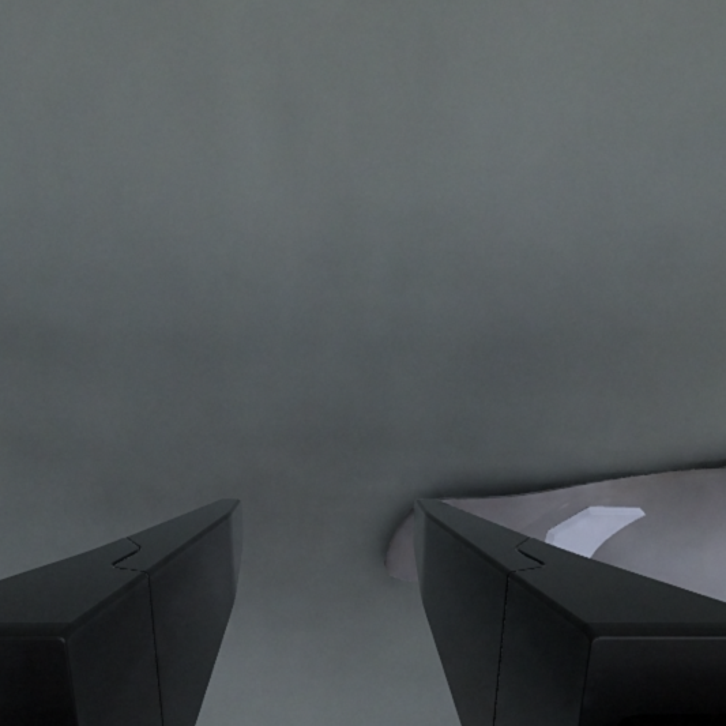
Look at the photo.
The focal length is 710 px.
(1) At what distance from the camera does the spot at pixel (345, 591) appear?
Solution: Approximately 8.4 inches.
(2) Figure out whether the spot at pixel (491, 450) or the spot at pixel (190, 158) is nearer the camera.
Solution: Closer: the spot at pixel (190, 158)
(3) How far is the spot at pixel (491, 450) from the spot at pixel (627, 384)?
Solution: It comes to 1.4 inches.
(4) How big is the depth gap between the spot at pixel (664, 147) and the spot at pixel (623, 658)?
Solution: The gap is 2.8 inches.
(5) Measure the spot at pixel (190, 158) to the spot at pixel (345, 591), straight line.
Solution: That's roughly 5.3 inches.
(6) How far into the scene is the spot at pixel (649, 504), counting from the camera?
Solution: Roughly 7.4 inches from the viewpoint.
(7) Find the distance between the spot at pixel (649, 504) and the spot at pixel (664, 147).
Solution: Roughly 3.7 inches.
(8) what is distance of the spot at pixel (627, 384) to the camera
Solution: Its depth is about 6.7 inches.
